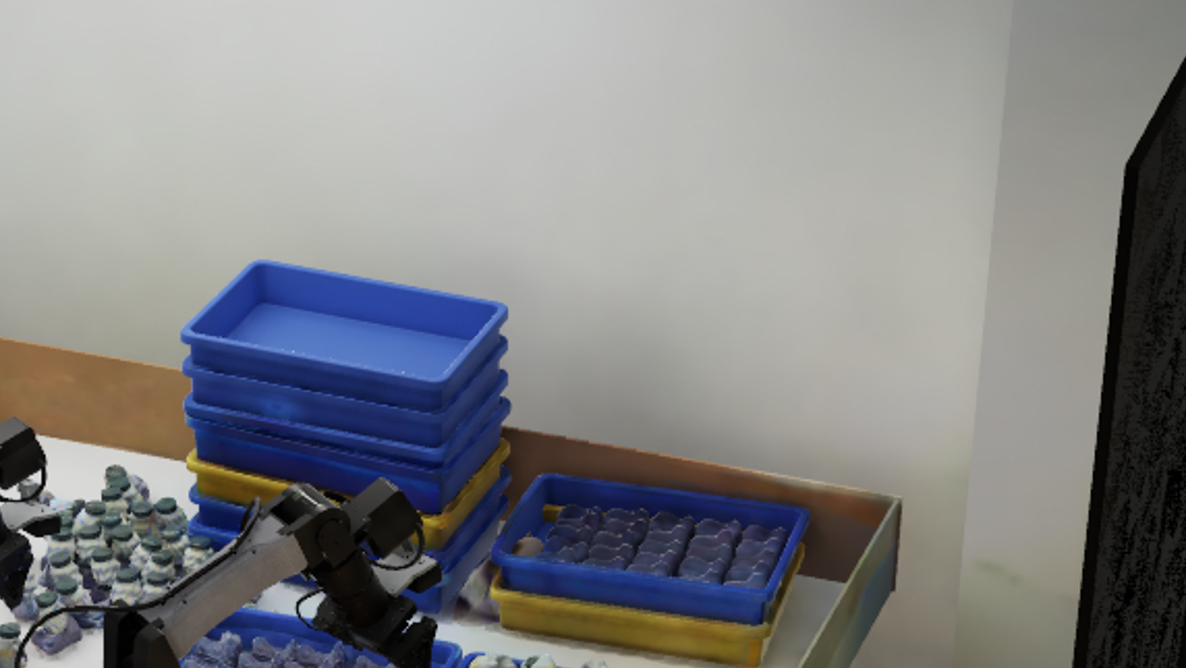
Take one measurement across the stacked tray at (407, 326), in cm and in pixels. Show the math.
True size ~ 38.7 cm
Edges: (203, 308), (482, 359)
Size in pixels = sqrt((482 - 203)**2 + (359 - 308)**2) = 284 px
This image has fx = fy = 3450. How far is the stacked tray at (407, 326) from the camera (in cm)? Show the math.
Depth = focal length * true size / size in pixels = 3450 * 38.7 / 284 = 470.1 cm
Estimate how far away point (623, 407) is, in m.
4.82
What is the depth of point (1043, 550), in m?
4.49
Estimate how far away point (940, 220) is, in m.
4.53
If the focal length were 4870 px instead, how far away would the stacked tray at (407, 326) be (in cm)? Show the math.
Depth = focal length * true size / size in pixels = 4870 * 38.7 / 284 = 663.6 cm
